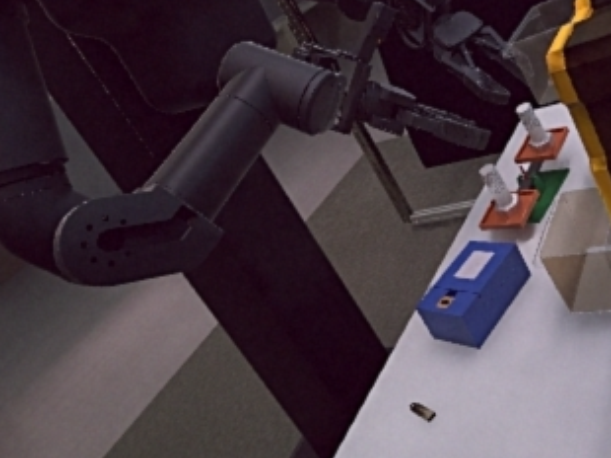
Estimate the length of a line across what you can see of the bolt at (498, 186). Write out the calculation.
Real size: about 8.2 cm
Edges: (487, 164), (513, 214)
Apparent size = sqrt((513 - 487)^2 + (214 - 164)^2) = 56 px
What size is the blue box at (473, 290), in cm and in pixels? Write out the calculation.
Real size: about 14.8 cm
Edges: (439, 339), (508, 242)
Apparent size = sqrt((508 - 439)^2 + (339 - 242)^2) = 119 px
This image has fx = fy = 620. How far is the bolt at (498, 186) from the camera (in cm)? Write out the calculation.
Depth = focal length * real size / apparent size = 620 * 8.2 / 56 = 90.8 cm
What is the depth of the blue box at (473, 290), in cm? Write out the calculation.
Depth = focal length * real size / apparent size = 620 * 14.8 / 119 = 77.1 cm
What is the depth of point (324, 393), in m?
1.002
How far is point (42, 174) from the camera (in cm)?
55.3
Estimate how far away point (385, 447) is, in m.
0.671
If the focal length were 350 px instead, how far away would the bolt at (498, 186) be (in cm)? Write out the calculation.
Depth = focal length * real size / apparent size = 350 * 8.2 / 56 = 51.2 cm
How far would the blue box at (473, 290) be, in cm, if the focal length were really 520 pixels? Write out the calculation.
Depth = focal length * real size / apparent size = 520 * 14.8 / 119 = 64.7 cm
